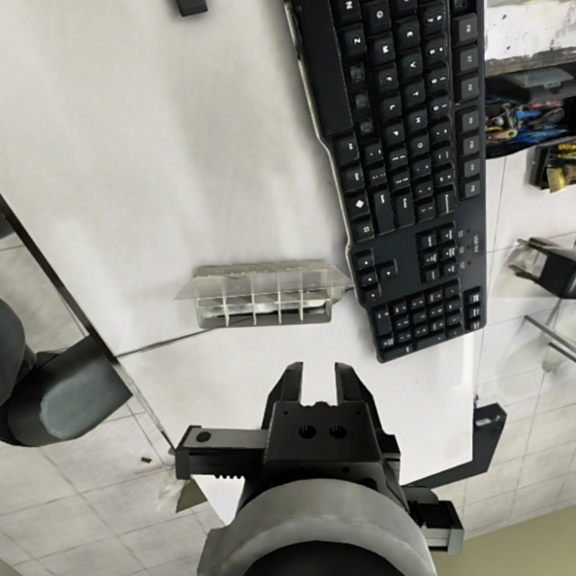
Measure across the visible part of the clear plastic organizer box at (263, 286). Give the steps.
Actual size ≈ 6.2 cm
Edge pixels: (262, 263), (265, 326)
Apparent size = √((265 - 262)² + (326 - 263)²) = 63 px
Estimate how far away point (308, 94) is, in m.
0.217
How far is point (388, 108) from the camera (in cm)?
22.6
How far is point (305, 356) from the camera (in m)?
0.336
